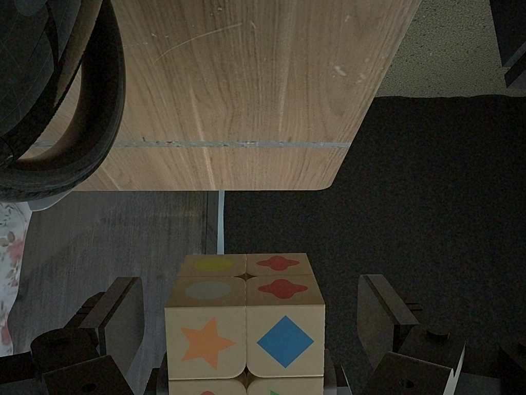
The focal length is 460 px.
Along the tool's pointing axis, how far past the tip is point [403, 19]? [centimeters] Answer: 29.6 centimetres
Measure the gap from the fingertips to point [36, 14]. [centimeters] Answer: 14.7 centimetres
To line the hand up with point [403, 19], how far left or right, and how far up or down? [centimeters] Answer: 13.8 centimetres right / 13.7 centimetres up
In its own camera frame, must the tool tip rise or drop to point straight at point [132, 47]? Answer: Up
